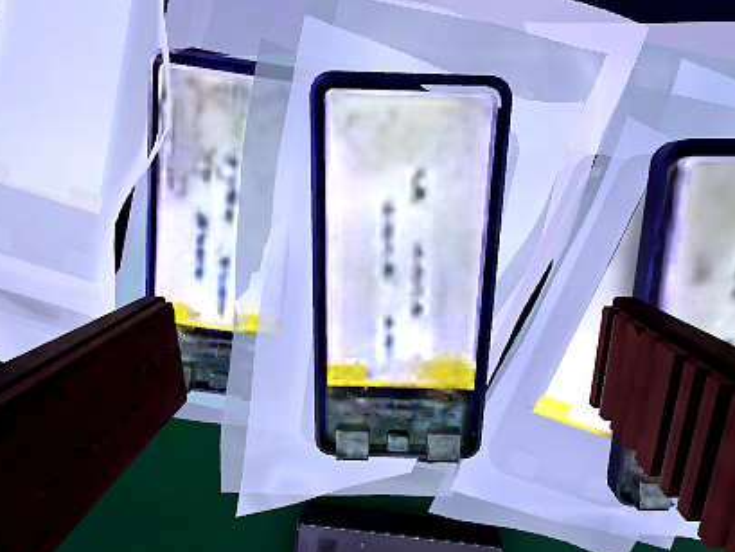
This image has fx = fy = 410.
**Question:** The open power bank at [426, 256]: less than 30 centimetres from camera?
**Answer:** yes

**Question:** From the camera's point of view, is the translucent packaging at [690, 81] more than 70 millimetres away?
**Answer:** yes

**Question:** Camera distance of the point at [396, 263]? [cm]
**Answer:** 14 centimetres

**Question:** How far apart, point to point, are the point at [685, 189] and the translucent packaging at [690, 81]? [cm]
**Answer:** 5 centimetres

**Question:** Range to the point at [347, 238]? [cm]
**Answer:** 14 centimetres

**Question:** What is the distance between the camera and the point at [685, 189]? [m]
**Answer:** 0.13 metres

